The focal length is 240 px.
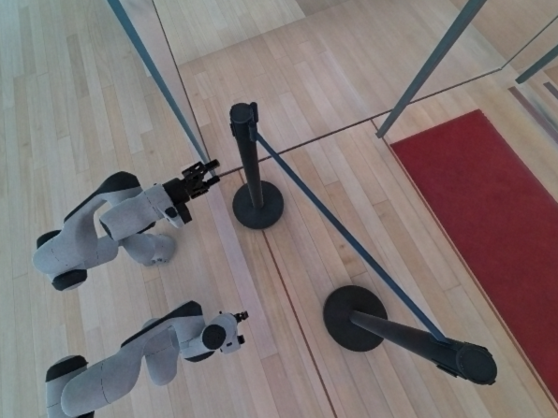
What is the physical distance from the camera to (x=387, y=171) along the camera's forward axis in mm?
1582

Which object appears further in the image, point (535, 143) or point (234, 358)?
point (535, 143)

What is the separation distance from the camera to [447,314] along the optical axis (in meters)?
1.365

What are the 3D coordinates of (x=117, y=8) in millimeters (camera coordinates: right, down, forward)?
(-399, -492, 541)

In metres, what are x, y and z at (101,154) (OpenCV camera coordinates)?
(-1.276, -0.388, 1.564)

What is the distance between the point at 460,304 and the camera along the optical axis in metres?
1.382

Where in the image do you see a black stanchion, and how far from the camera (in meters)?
(357,309), 1.307 meters

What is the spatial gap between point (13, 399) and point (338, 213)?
210.0cm

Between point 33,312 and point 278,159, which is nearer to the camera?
point 278,159

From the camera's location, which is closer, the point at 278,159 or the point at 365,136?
the point at 278,159

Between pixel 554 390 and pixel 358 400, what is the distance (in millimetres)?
880

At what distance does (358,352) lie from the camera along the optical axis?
4.249ft

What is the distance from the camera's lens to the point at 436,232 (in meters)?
1.485

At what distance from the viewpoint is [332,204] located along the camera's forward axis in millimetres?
1512

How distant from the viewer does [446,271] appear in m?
1.426

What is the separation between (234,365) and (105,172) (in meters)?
1.477

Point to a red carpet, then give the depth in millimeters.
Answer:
[491, 235], 1487 millimeters

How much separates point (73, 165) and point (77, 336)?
1132 mm

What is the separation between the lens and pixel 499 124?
1.689 m
